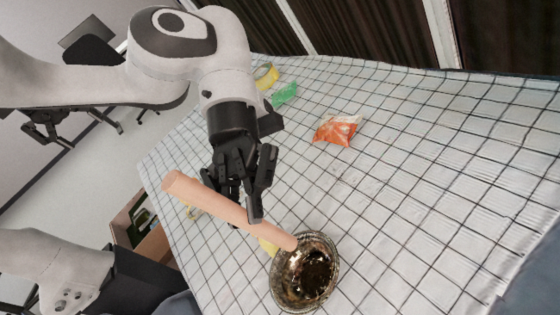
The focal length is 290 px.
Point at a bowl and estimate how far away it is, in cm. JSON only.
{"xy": [313, 278], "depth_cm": 48.9}
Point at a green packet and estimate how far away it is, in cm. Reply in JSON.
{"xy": [279, 100], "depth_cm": 90.3}
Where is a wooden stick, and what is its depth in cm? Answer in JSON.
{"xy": [233, 214], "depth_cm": 36.0}
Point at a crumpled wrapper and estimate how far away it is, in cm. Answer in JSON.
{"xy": [336, 124], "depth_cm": 65.2}
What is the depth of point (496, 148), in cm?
46.3
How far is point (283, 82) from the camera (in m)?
0.980
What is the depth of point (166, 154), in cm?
113.5
